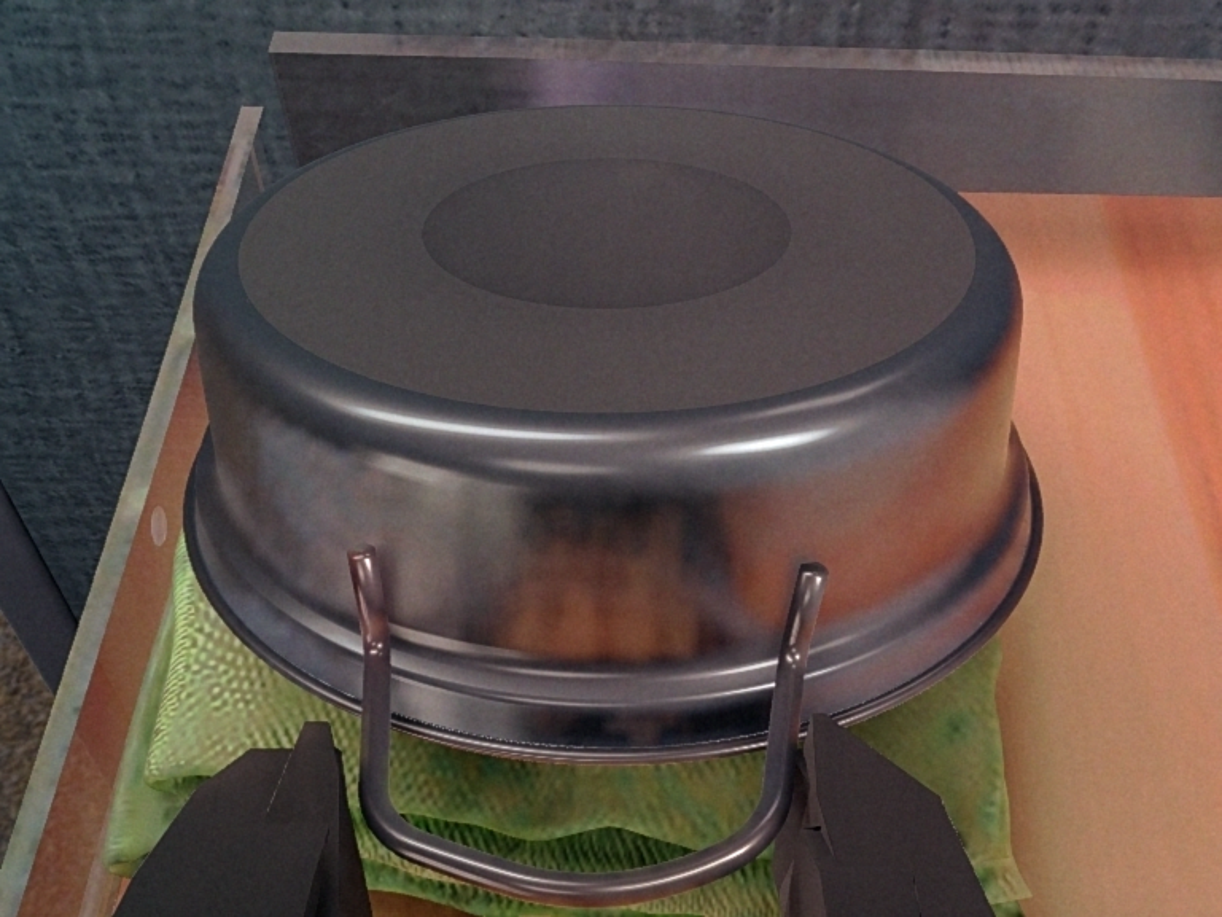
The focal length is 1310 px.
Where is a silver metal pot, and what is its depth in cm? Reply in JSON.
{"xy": [467, 508], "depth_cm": 10.8}
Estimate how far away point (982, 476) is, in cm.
12.7
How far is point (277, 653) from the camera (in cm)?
12.6
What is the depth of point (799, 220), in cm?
14.0
